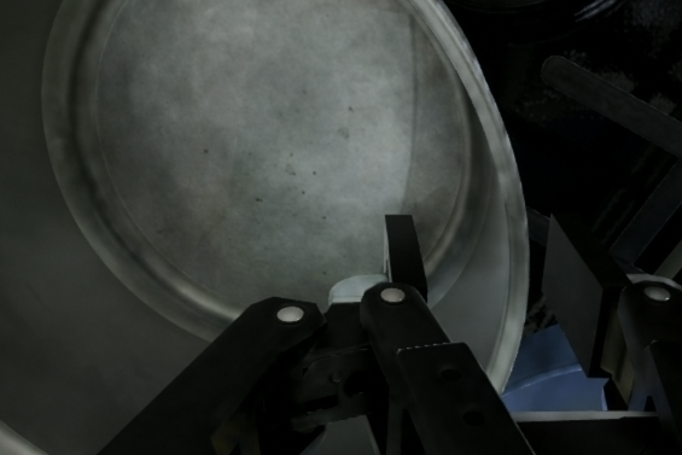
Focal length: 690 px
| L/R offset from the fingertips to pixel (138, 194) | Left: 11.6 centimetres. |
| end effector tip to pixel (310, 174) distance | 9.9 centimetres. |
| approach-axis distance from the gripper tips to pixel (138, 194) | 10.5 centimetres. |
